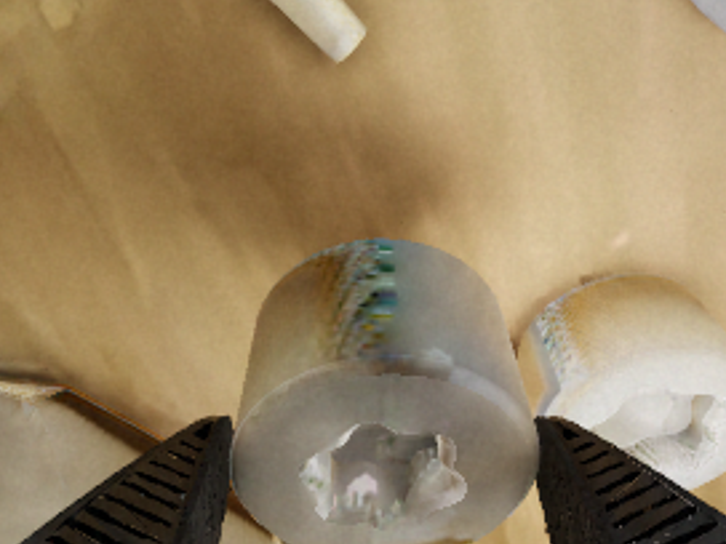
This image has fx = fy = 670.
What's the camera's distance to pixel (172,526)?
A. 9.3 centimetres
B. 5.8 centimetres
A
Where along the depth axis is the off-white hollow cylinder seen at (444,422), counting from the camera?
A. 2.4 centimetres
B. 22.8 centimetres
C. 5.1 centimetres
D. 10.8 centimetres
D
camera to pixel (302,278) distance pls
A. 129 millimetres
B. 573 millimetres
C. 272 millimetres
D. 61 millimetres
A
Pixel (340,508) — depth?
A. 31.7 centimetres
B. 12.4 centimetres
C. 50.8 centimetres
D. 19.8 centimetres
B
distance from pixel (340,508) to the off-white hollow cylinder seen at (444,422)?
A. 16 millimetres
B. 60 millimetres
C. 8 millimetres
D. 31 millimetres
D
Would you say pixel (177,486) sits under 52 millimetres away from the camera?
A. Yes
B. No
B
